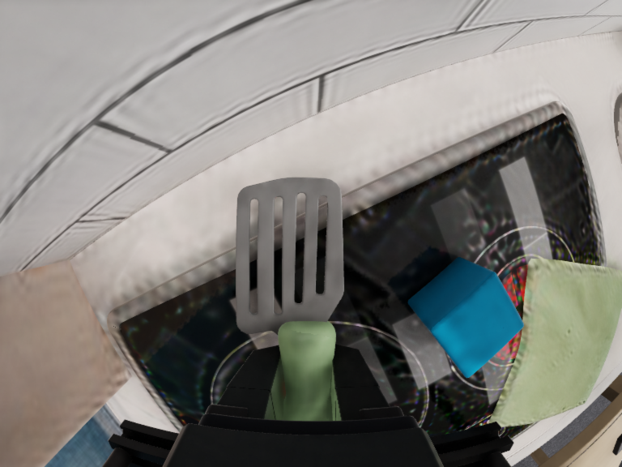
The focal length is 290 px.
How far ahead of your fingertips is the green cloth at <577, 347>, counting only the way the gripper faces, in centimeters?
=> 2.1cm.
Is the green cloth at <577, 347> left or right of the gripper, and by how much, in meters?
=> 0.167m right.
